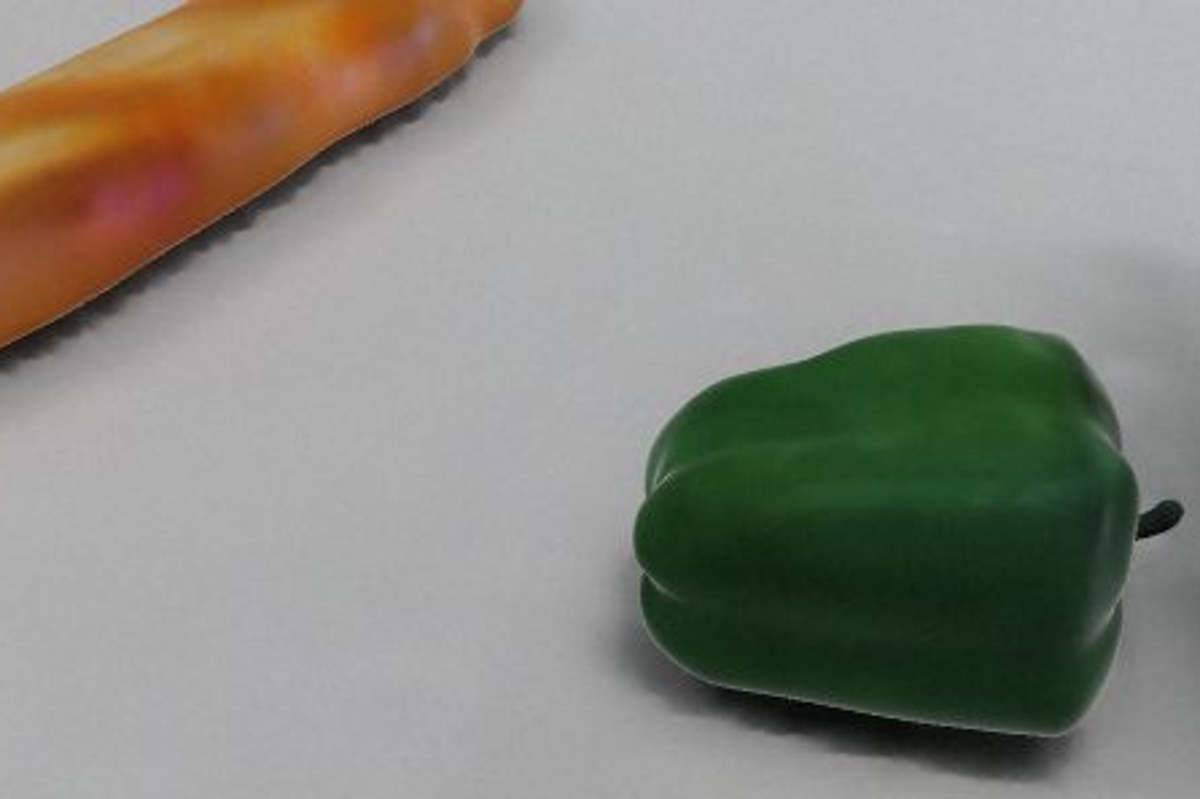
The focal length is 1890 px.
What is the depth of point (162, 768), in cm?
33.9
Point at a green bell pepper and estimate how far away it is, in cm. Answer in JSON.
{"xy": [843, 485], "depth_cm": 33.1}
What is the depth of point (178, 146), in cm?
43.6
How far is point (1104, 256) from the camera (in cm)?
51.3
